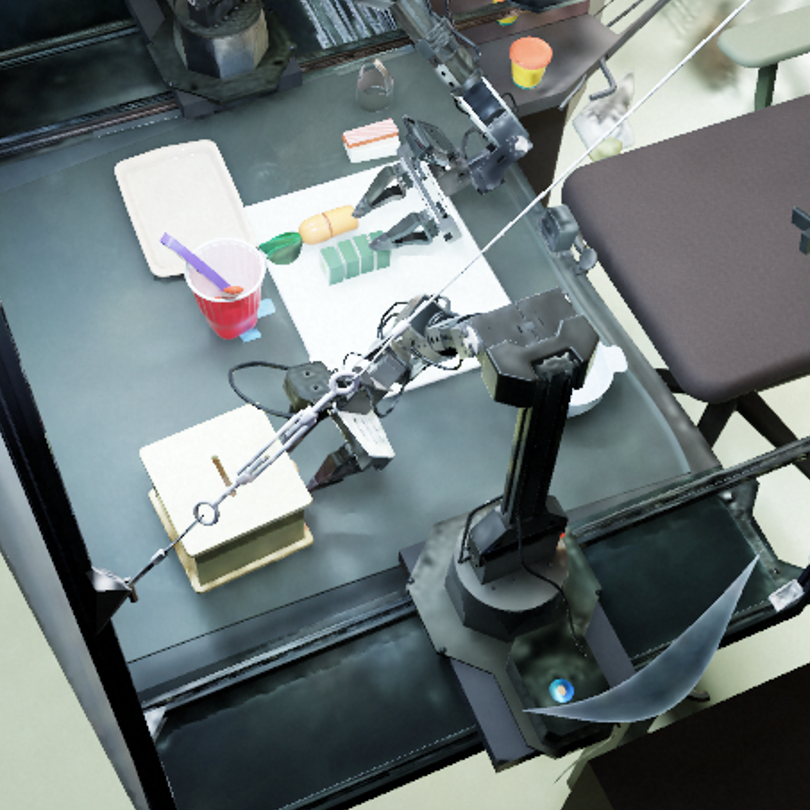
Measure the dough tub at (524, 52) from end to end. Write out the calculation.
True size: about 8.3 cm
Edges: (531, 37), (531, 88)
Apparent size = 88 - 37 = 51 px
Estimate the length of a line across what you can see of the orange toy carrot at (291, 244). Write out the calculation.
True size: about 9.4 cm
Edges: (266, 258), (328, 225)
Apparent size = sqrt((328 - 266)^2 + (258 - 225)^2) = 70 px
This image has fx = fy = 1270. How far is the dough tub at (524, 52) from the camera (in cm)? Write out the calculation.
Distance = focal length * true size / apparent size = 1270 * 8.3 / 51 = 206.7 cm
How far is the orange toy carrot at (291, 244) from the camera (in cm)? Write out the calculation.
Distance = focal length * true size / apparent size = 1270 * 9.4 / 70 = 170.5 cm
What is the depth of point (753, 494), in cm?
155.8
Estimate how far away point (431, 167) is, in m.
1.629
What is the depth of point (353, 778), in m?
1.344
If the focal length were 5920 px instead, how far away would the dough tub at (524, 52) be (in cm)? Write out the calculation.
Distance = focal length * true size / apparent size = 5920 * 8.3 / 51 = 963.5 cm
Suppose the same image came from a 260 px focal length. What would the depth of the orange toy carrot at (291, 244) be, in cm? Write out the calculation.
Distance = focal length * true size / apparent size = 260 * 9.4 / 70 = 34.9 cm
